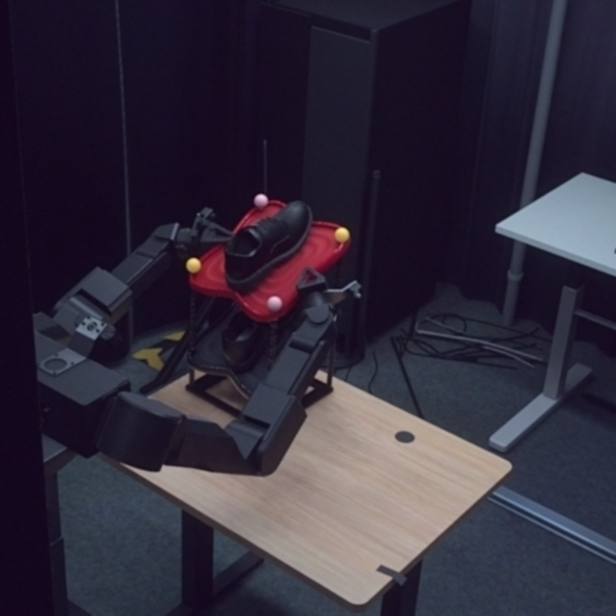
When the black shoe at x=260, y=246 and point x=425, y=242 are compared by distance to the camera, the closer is the black shoe at x=260, y=246.
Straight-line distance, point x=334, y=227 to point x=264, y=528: 2 ft.
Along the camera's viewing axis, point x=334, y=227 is 9 ft out.
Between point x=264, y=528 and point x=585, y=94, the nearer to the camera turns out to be point x=264, y=528.
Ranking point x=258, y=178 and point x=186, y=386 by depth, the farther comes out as point x=258, y=178.
